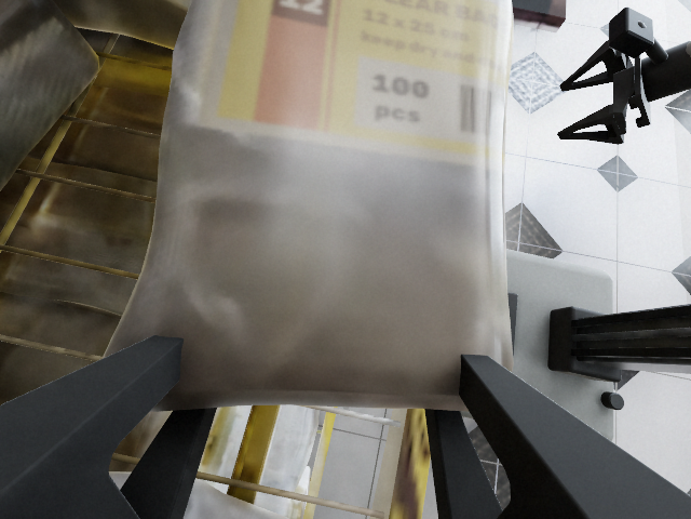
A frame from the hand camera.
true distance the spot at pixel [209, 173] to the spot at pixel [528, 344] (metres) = 0.970
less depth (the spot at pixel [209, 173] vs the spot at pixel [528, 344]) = spot at pixel [209, 173]
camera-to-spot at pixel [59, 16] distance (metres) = 0.196
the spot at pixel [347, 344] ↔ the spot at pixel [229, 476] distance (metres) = 0.287
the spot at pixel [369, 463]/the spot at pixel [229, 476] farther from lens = spot at pixel [369, 463]
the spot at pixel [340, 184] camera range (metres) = 0.088
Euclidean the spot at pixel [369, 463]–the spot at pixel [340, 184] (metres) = 1.068
